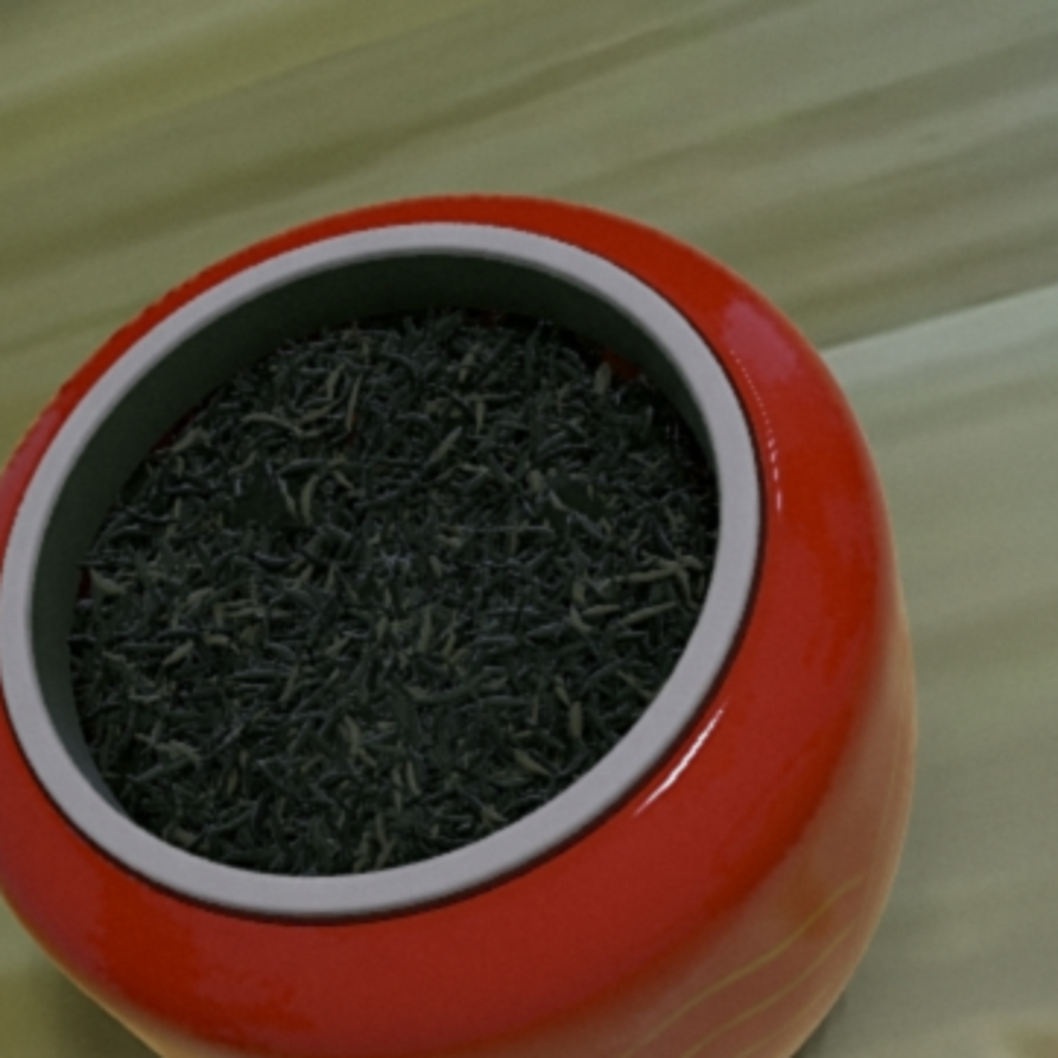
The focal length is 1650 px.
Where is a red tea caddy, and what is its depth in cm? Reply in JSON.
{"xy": [454, 1044], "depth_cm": 17.9}
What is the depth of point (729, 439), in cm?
19.0
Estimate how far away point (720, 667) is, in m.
0.179
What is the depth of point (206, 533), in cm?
22.5
